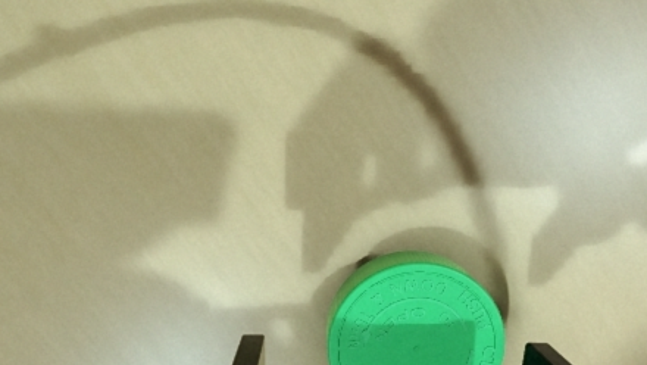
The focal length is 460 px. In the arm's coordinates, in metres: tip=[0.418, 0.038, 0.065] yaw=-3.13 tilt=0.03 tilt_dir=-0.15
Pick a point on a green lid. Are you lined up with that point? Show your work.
Green lid: pixel (441, 340)
Going straight down, the gripper lands at: (382, 334)
Offset right in the image ≈ 0.023 m
Offset up in the image ≈ -0.002 m
Image right, in the arm's axes = (cos(yaw), sin(yaw)) = (cos(-3.13), sin(-3.13)) = (-1.000, -0.012)
Image up, in the arm's axes = (-sin(yaw), cos(yaw)) = (0.012, -1.000)
Move = offset right · image right + offset up · image up = 0.023 · (-1.000, -0.012) + (-0.002) · (0.012, -1.000) = (-0.023, 0.002) m
New position = tip + move = (0.418, 0.038) + (-0.023, 0.002) = (0.395, 0.040) m
Length of the move = √((-0.023)² + 0.002²) = 0.023 m
Lined up (within 0.02 m)? 0.023 ≥ 0.02, so no
